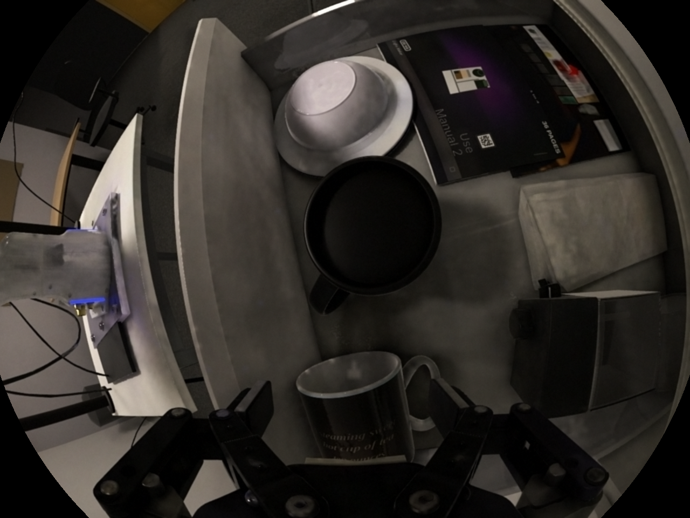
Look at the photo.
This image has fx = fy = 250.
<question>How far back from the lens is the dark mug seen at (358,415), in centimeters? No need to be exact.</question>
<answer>Maybe 15 centimeters.</answer>
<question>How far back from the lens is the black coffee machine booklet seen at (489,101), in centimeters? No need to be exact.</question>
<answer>Maybe 19 centimeters.</answer>
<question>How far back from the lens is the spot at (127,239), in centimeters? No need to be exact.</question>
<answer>Maybe 31 centimeters.</answer>
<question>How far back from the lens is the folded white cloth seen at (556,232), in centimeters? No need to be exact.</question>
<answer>Maybe 16 centimeters.</answer>
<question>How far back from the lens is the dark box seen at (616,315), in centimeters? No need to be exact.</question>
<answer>Maybe 10 centimeters.</answer>
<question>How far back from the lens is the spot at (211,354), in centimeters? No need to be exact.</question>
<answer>Maybe 13 centimeters.</answer>
